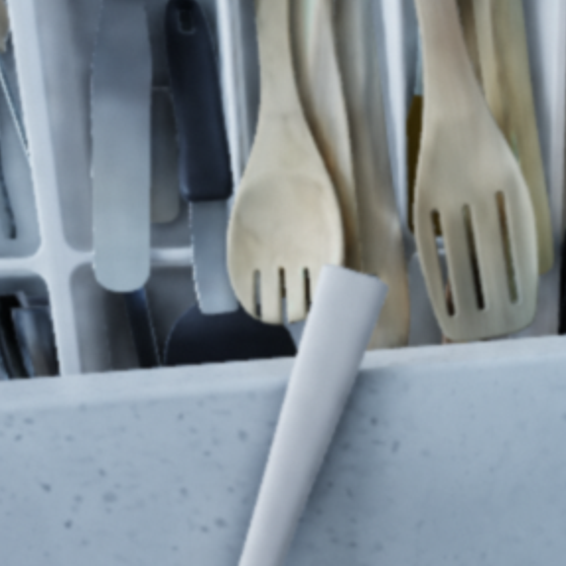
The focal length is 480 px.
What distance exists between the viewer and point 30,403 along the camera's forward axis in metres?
0.161

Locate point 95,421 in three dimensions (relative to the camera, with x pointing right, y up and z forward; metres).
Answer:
(-0.061, -0.048, 0.162)

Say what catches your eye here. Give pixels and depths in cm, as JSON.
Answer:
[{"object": "wooden slotted spoon", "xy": [304, 202], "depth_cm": 25.8}, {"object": "wooden utensil", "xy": [320, 93], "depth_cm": 27.4}, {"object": "wooden slotted turner", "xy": [466, 137], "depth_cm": 25.0}]

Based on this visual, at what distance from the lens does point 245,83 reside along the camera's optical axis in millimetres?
308

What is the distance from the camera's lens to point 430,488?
169 millimetres

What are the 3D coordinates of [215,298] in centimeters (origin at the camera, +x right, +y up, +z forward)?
(-3.2, -1.2, 26.0)

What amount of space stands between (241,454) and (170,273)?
167 millimetres

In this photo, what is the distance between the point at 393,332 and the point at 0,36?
0.259 meters

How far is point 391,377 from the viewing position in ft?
0.549

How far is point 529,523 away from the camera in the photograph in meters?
0.171

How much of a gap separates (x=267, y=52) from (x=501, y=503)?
246 millimetres

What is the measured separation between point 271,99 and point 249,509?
20.5 cm

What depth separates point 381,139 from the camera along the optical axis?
0.278 meters

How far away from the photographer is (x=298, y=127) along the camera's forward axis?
0.873 feet

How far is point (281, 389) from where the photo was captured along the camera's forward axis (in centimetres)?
16.5
